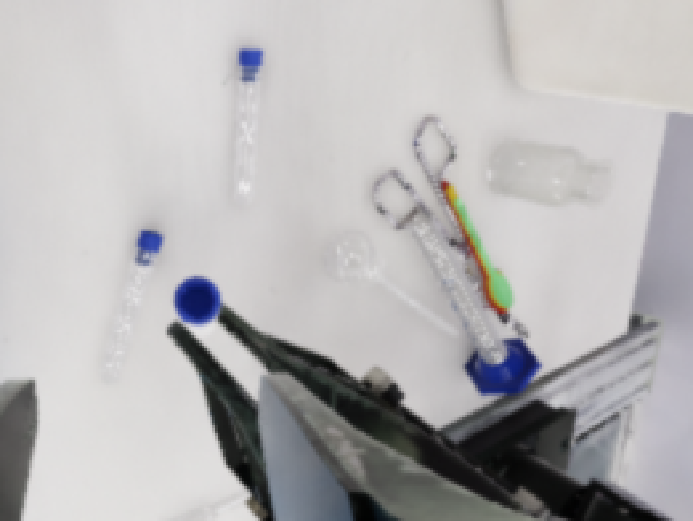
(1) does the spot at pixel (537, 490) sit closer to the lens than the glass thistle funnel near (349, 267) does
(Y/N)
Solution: N
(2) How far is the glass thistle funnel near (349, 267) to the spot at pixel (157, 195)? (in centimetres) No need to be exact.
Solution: ~16 centimetres
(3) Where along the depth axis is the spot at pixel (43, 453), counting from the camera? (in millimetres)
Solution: ~341 millimetres
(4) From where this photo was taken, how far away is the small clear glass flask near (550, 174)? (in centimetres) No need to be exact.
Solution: ~51 centimetres
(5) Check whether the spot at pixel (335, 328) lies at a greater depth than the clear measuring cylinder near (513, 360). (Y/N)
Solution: N
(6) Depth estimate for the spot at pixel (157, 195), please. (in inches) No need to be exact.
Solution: ~14 inches
